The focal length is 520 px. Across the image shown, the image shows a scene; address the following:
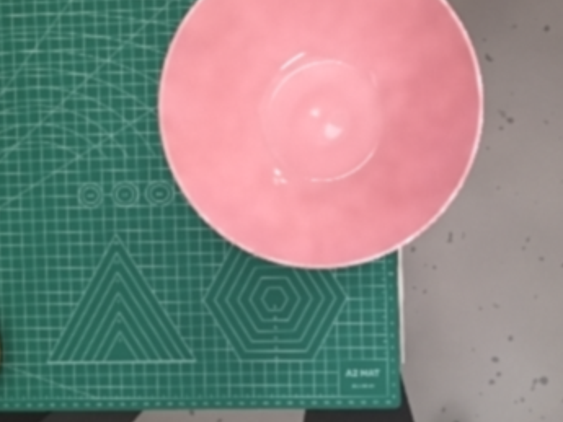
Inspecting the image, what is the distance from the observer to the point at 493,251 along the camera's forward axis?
1.148 m

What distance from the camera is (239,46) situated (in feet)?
1.234

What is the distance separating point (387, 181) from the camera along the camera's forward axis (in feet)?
1.266

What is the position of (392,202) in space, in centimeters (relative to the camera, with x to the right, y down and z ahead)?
(8.0, -0.6, 36.9)

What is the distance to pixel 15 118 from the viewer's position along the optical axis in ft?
1.452

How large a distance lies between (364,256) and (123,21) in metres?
0.277

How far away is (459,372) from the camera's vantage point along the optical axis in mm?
1178

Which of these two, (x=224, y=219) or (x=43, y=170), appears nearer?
(x=224, y=219)

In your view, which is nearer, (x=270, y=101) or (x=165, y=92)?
(x=165, y=92)

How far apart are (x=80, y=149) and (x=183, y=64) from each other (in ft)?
0.476

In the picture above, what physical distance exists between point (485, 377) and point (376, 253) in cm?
100.8

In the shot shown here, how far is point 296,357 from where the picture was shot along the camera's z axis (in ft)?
1.404

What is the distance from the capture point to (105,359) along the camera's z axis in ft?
1.470

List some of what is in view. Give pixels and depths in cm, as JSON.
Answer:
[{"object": "pink bowl", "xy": [322, 126], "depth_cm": 40.6}]

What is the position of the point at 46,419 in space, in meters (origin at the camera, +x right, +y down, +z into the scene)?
(-0.323, 0.288, 0.756)

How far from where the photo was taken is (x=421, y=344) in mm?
1184

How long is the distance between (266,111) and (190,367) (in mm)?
219

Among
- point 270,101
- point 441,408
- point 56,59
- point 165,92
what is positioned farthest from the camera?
point 441,408
